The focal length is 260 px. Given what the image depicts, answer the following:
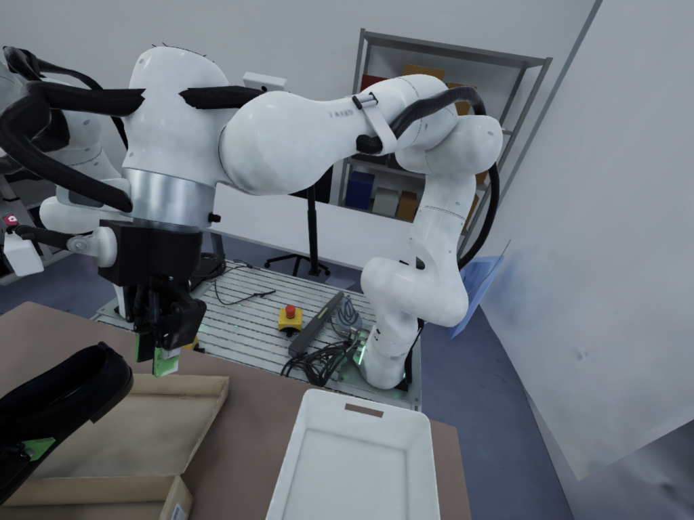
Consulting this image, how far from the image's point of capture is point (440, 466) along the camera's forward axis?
538mm

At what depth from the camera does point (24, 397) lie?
0.351m

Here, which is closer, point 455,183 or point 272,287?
point 455,183

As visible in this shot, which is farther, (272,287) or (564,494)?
(564,494)

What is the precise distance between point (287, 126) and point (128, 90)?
0.155 meters

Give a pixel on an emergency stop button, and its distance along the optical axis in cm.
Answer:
(288, 315), 87.3 cm

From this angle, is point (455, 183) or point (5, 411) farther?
point (455, 183)

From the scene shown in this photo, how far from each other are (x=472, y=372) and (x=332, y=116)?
1.956 meters

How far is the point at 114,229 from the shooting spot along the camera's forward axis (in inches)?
9.91

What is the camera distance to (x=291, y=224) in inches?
54.42

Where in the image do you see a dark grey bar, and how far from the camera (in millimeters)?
(297, 347), 810 millimeters

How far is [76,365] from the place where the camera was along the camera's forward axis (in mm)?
388

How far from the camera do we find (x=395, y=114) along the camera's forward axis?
335 mm

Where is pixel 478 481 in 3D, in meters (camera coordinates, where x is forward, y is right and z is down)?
(1.258, 0.634, 1.073)

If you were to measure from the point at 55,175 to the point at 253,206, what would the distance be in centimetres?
136.0

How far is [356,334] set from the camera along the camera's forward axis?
0.858 m

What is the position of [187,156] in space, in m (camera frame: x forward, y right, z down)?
(0.268, -0.164, -0.106)

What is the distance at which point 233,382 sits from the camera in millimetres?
617

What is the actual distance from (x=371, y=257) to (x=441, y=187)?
68.7 centimetres
